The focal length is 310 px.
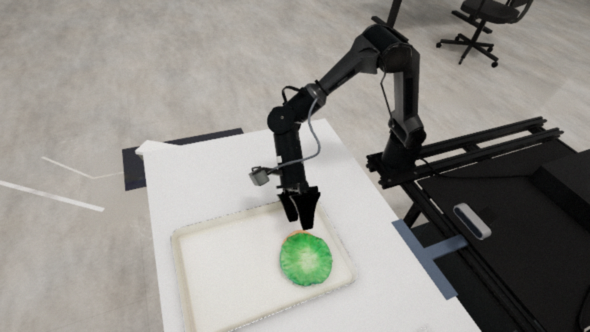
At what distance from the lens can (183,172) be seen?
2.776 ft

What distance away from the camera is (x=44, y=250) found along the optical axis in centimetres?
142.0

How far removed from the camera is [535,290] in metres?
0.736

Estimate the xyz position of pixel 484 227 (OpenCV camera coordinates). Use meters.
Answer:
(0.413, 0.135, 0.672)

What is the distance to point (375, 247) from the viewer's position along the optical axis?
0.743m

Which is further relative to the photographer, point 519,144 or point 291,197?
point 519,144

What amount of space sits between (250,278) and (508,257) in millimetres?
658

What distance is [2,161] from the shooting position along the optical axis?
5.737 feet

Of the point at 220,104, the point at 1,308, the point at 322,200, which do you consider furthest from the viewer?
the point at 220,104

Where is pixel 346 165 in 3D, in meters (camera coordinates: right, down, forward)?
(0.153, -0.001, 0.924)

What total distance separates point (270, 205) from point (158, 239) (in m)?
0.268

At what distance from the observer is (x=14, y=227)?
4.866ft

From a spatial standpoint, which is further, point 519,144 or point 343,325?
point 519,144

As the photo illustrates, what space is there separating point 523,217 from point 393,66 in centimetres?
64.7

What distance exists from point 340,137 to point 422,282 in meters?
1.558

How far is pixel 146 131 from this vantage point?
6.673ft

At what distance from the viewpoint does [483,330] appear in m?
0.993
